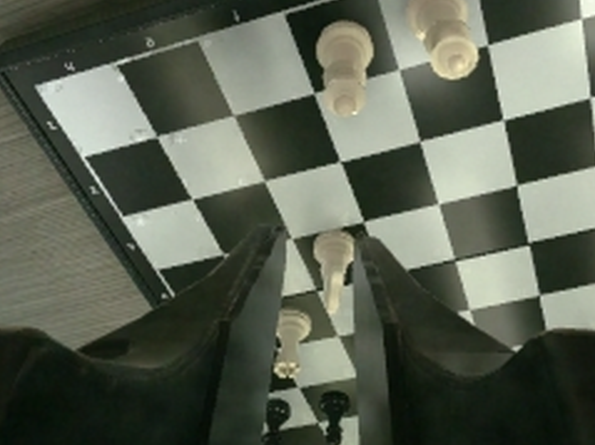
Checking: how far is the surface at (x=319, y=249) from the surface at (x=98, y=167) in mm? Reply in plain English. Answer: distance from the surface at (x=319, y=249) to the surface at (x=98, y=167) is roughly 95 millimeters
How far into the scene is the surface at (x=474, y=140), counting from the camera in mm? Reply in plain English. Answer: From the viewpoint of this photo, the surface at (x=474, y=140) is 213 millimeters away.
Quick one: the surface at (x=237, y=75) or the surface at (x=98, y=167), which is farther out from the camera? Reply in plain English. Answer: In terms of distance to the camera, between the surface at (x=98, y=167) and the surface at (x=237, y=75) the larger belongs to the surface at (x=98, y=167).
